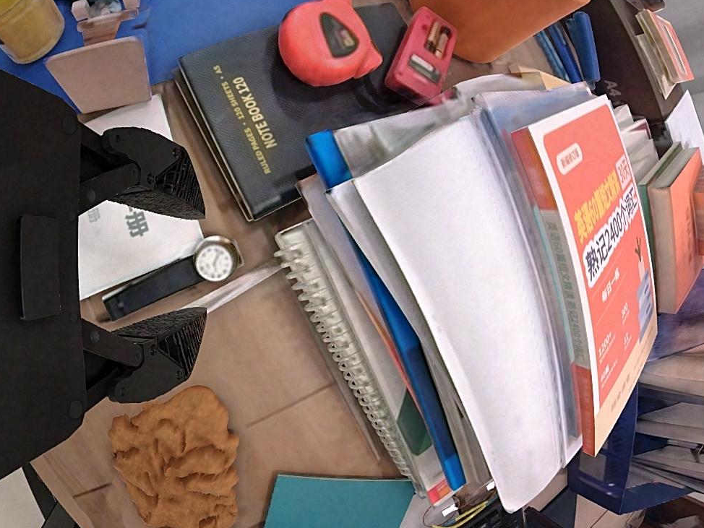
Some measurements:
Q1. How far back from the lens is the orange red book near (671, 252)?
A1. Approximately 0.286 metres.

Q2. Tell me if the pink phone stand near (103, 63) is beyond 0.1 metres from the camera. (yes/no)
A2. Yes.

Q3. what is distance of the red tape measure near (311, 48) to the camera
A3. Approximately 0.216 metres.

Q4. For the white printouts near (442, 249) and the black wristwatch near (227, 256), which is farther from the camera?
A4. The black wristwatch.

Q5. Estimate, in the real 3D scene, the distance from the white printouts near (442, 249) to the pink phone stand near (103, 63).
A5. Approximately 0.256 metres.

